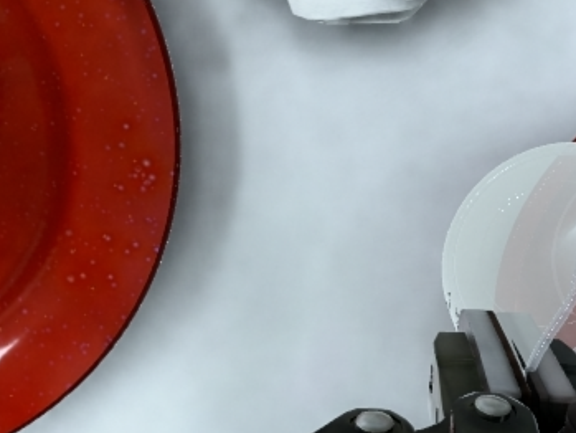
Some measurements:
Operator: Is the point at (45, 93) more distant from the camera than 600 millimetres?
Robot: nope
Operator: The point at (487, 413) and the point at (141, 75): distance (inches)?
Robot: 7.7 inches
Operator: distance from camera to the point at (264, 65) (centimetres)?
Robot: 31.2 centimetres
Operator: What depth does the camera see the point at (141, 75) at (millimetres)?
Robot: 279 millimetres
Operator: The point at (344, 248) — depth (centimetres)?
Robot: 33.8 centimetres
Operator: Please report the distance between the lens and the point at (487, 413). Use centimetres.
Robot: 11.9 centimetres
